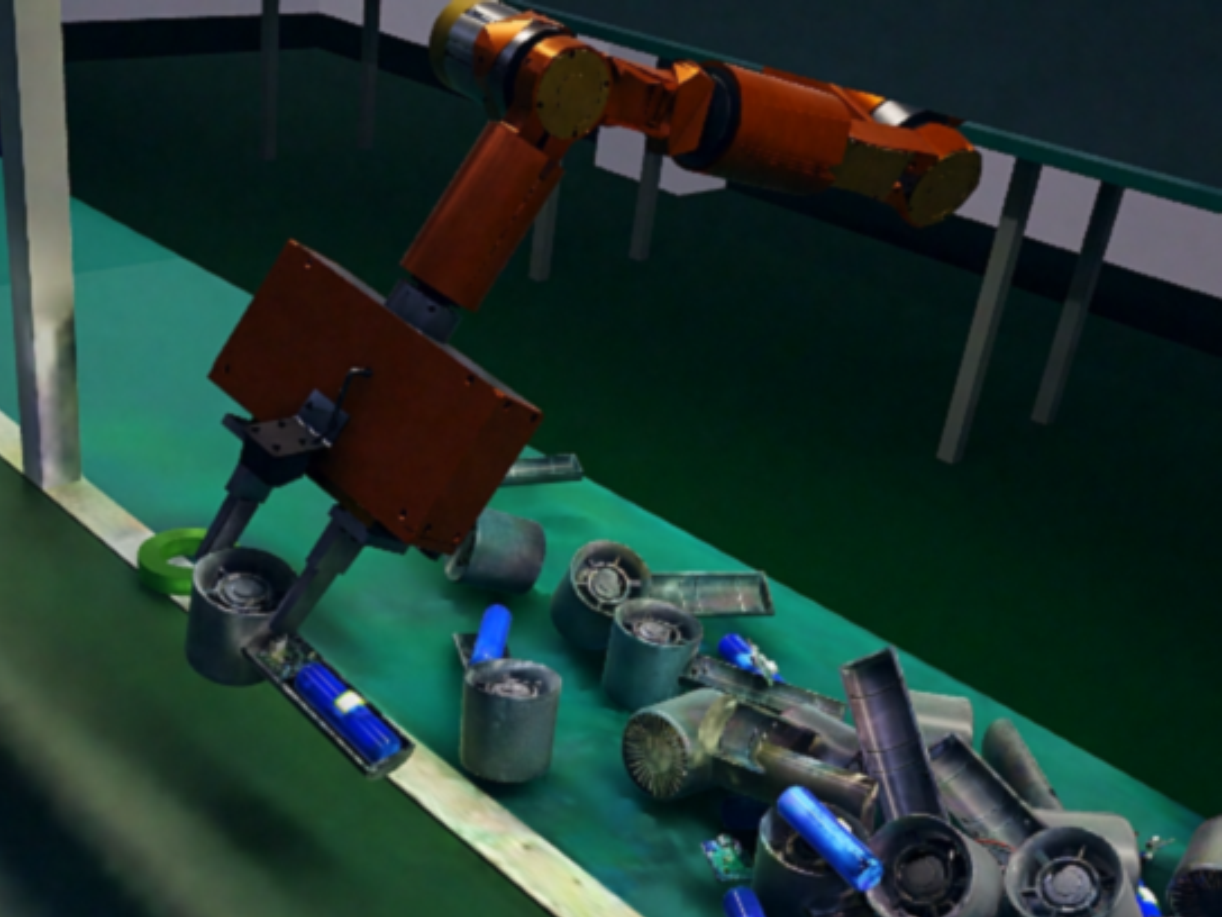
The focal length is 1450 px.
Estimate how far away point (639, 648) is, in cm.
84.3
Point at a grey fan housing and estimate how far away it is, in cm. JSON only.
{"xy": [504, 747], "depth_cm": 77.5}
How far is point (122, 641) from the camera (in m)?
0.886
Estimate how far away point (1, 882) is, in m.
0.697
